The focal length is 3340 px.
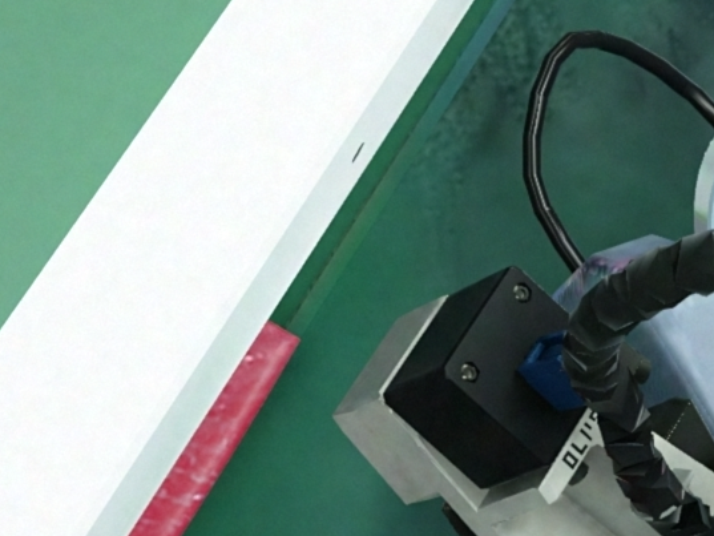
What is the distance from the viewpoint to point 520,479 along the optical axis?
64.8 centimetres

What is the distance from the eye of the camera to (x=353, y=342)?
101.5 cm

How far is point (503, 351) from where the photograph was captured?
63.9cm

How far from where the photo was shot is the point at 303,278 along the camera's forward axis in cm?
102.7

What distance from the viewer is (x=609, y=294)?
0.567 meters

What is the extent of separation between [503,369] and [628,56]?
41.1 cm

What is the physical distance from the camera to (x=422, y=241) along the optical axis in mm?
1038

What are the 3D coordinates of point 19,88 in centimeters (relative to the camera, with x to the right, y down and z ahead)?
(-4.8, -2.6, 47.7)

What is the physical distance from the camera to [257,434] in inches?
39.07

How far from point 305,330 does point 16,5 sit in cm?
53.4

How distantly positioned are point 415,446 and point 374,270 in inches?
14.79

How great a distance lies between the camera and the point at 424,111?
41.84 inches

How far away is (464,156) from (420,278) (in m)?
0.049

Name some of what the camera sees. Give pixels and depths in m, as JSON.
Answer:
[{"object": "black power cable", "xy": [708, 104], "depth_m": 1.046}]

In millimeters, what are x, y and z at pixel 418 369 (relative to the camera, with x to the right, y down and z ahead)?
(12, 19, 643)
